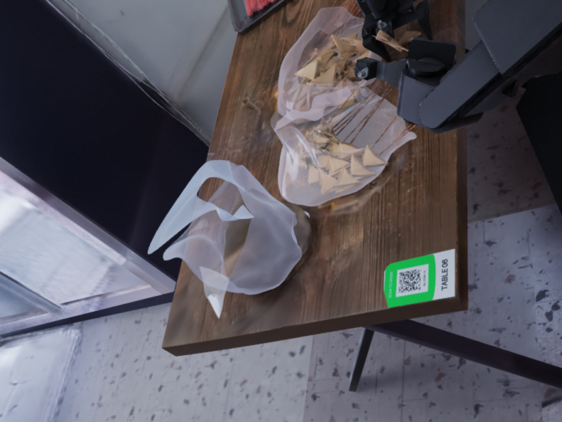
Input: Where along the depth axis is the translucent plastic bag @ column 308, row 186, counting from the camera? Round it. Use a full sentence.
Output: From where the picture was taken, the translucent plastic bag @ column 308, row 186 is about 4 ft away.
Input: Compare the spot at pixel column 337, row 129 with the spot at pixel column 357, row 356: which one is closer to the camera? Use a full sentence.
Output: Looking at the spot at pixel column 337, row 129 and the spot at pixel column 357, row 356, what sits nearer the lens is the spot at pixel column 337, row 129.
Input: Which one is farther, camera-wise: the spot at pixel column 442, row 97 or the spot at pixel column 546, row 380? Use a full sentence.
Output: Out of the spot at pixel column 442, row 97 and the spot at pixel column 546, row 380, the one further from the camera is the spot at pixel column 546, row 380.
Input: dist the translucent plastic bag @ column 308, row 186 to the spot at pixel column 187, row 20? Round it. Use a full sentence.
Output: A string stretched from the translucent plastic bag @ column 308, row 186 to the spot at pixel column 187, row 20 would measure 4 ft.
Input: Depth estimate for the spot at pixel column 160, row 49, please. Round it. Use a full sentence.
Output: The spot at pixel column 160, row 49 sits 8 ft from the camera.
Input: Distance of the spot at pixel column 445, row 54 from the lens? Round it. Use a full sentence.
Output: The distance from the camera to the spot at pixel column 445, row 54 is 3 ft.
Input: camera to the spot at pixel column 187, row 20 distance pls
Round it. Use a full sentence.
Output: The spot at pixel column 187, row 20 has a depth from the camera of 8 ft.
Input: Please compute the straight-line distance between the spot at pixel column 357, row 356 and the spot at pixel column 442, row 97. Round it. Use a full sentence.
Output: A string stretched from the spot at pixel column 357, row 356 to the spot at pixel column 442, row 97 would measure 3 ft.
